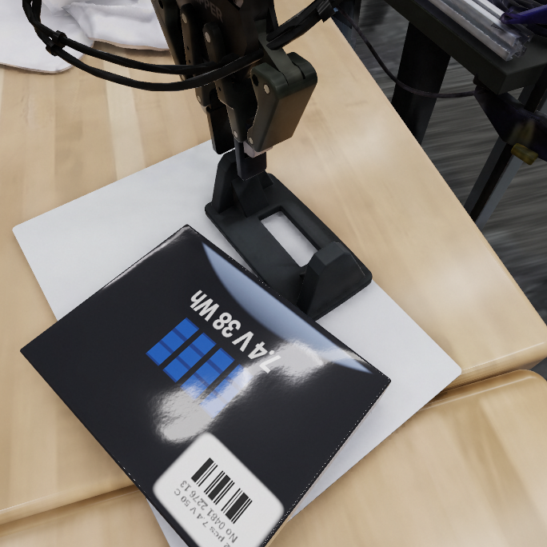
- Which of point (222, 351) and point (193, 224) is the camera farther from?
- Point (193, 224).
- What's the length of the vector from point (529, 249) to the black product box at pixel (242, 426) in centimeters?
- About 168.2 centimeters.
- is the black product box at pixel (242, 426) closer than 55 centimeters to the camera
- Yes.
